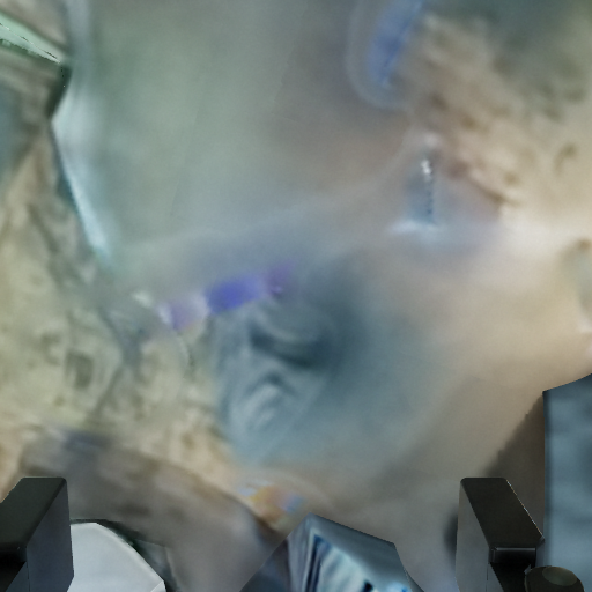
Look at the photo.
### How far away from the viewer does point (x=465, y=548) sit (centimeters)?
10.9 centimeters

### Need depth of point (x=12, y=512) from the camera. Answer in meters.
0.102 meters

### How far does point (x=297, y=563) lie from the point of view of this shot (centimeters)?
26.8 centimeters

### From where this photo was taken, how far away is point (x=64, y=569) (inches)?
4.4 inches

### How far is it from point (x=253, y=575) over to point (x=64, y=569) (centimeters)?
19.5 centimeters

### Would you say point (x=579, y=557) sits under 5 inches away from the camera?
no

